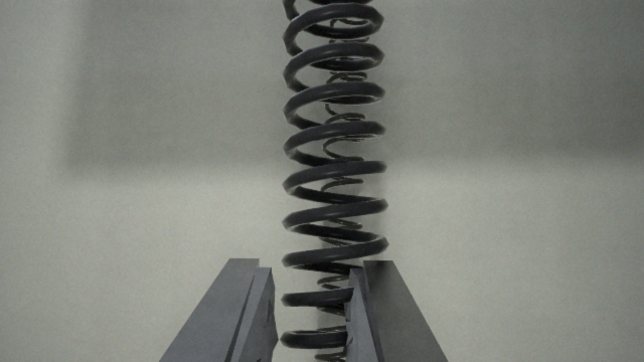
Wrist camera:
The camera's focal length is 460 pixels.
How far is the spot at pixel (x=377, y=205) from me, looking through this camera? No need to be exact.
7 cm

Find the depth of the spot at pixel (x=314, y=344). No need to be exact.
6 cm

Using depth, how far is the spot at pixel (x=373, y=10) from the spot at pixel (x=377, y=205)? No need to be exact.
3 cm

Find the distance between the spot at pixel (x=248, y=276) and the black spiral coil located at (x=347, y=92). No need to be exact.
3 cm

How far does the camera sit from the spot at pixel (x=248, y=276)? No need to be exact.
6 cm

